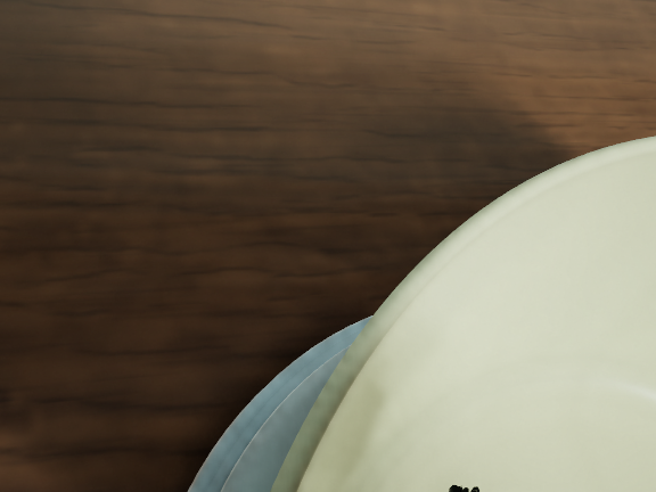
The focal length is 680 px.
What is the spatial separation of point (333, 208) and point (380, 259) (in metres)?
0.019

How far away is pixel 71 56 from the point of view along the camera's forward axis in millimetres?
188

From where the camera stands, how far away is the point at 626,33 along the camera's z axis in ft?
0.817

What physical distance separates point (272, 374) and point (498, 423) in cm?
5.8

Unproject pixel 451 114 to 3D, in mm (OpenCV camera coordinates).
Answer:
(39, -41, 215)

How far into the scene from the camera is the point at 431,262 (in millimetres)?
78

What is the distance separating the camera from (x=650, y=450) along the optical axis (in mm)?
147

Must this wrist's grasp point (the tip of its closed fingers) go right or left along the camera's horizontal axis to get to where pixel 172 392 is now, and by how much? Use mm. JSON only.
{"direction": "left", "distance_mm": 37}

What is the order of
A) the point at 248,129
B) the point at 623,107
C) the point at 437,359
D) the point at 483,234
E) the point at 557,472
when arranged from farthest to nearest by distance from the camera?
the point at 623,107
the point at 248,129
the point at 557,472
the point at 437,359
the point at 483,234

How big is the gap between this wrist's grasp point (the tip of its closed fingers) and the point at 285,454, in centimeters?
4.8

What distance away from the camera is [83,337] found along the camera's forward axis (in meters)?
0.164

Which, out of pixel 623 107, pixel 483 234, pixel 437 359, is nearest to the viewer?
pixel 483 234

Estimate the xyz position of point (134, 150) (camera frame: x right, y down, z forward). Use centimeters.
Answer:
(-5.1, -2.5, 18.3)

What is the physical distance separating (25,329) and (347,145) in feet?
0.325

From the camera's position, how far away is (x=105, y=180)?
0.178 metres

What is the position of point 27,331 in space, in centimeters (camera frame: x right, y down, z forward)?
(-7.0, 2.0, 16.1)

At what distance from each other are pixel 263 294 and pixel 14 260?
0.198ft

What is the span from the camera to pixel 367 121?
0.206 metres

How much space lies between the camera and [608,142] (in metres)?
0.228

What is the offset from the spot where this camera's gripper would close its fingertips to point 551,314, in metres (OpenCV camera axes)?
(0.043, -0.024, 0.047)

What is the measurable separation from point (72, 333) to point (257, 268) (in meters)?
0.048

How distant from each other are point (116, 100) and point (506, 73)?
125 mm

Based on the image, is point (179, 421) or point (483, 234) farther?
point (179, 421)

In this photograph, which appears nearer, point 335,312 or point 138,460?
point 138,460

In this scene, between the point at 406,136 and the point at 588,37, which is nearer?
the point at 406,136

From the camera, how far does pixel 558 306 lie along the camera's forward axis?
129 mm
